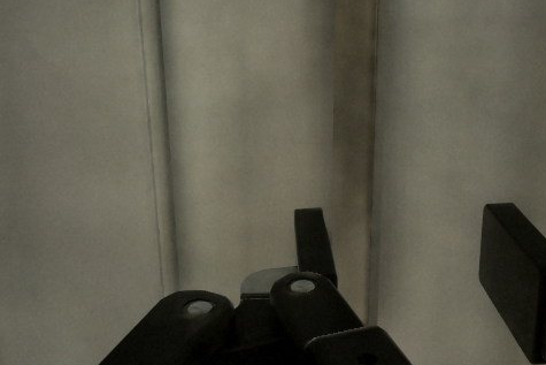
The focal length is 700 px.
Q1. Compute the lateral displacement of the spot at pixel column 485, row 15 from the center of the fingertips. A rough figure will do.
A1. Close to 3 cm right.

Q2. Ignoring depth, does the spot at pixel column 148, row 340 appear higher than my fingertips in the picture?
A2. No.

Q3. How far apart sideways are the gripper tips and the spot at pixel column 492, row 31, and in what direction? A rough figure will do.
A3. Approximately 3 cm right.

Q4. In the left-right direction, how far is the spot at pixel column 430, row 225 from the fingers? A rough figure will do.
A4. 2 cm right to line up with the spot at pixel column 430, row 225.

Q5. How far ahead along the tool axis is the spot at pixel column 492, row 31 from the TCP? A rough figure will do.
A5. About 4 cm.

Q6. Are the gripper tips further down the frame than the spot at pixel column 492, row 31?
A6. Yes.

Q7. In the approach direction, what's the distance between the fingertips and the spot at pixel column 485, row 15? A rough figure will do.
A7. 4 cm forward.

